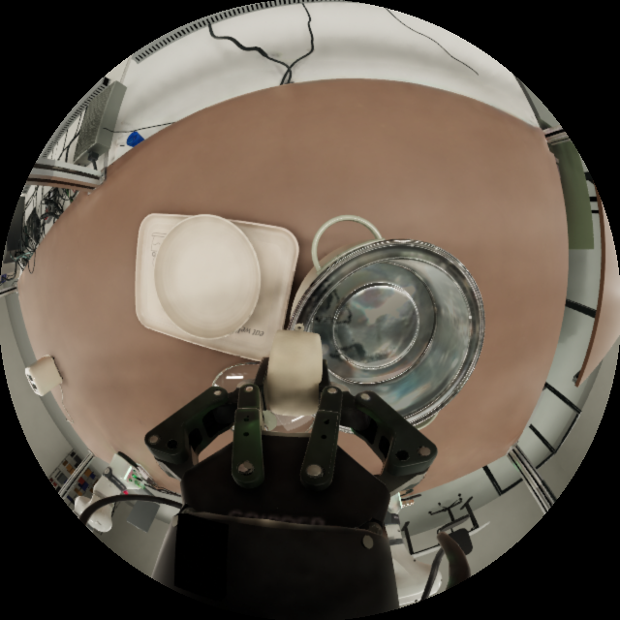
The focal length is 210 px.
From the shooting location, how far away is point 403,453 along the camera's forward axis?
0.235 ft

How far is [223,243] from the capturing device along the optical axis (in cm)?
30.5

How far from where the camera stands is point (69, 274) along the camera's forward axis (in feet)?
1.071

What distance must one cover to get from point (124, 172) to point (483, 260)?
0.747m

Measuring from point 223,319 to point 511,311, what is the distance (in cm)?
59.8

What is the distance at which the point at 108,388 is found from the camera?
0.424m

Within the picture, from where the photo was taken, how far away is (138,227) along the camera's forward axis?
0.301 meters

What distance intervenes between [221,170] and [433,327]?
422 millimetres

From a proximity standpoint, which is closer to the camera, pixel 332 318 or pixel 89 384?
pixel 332 318

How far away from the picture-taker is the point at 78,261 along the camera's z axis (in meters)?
0.317

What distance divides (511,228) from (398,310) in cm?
33.9

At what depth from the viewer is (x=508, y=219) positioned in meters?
0.278

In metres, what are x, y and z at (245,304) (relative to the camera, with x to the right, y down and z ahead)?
(-0.101, -0.008, 0.326)

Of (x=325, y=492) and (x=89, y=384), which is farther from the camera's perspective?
(x=89, y=384)

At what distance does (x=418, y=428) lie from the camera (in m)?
0.260

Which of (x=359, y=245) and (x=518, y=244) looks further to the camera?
(x=518, y=244)

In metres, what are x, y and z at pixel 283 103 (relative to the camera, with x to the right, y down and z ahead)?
(-0.045, -0.349, 0.241)
